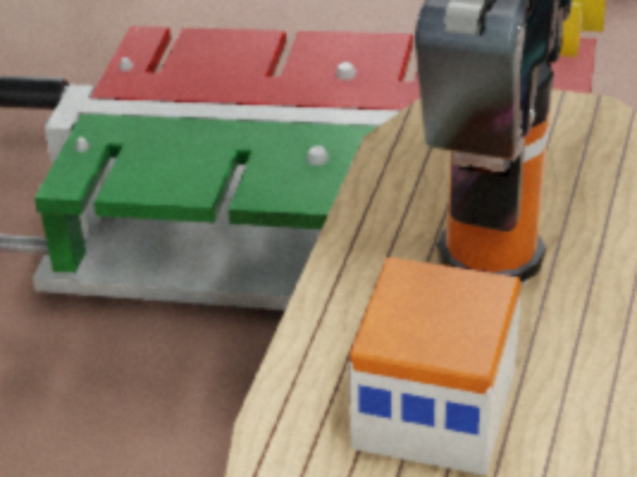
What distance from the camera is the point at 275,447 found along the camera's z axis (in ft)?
1.570

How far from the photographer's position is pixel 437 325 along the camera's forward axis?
17.91 inches

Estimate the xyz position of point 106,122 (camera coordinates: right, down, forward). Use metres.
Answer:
(-0.121, -0.066, 0.873)

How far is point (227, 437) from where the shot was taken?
31.21 inches

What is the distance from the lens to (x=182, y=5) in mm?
1177

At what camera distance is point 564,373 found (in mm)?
500

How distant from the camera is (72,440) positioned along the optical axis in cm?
79.7

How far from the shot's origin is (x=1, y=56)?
1.133 m

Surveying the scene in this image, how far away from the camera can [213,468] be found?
30.51 inches
